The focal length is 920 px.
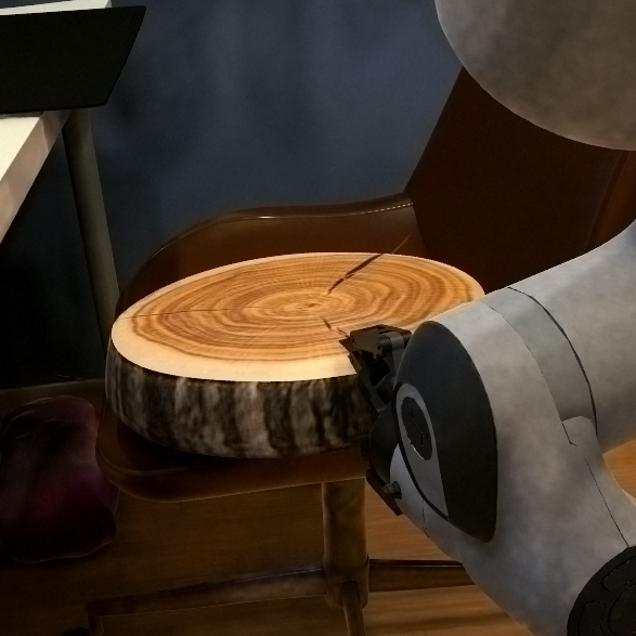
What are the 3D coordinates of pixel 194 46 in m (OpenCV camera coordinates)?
(-0.185, -0.406, 1.384)

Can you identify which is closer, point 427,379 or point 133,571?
point 427,379

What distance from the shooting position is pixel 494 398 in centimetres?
41.0

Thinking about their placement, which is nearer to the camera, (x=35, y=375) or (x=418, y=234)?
(x=418, y=234)

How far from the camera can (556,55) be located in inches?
10.03

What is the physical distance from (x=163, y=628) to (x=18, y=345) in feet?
1.925

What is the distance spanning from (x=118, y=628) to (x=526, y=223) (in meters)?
0.775

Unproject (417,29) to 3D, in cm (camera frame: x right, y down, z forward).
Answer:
(15.2, -44.0, 142.5)

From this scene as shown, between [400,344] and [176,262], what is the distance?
56.9 centimetres

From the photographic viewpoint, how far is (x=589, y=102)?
10.44 inches

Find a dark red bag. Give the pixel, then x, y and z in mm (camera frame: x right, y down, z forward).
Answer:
(73, 502), at (-351, 264, 1299)

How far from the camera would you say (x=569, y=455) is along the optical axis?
414mm

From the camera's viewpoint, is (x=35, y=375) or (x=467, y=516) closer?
(x=467, y=516)

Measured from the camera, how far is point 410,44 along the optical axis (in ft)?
4.705

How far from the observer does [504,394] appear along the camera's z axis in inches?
16.15

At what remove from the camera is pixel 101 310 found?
1.386m

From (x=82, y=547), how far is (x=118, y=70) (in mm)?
732

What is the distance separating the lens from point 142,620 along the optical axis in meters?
1.254
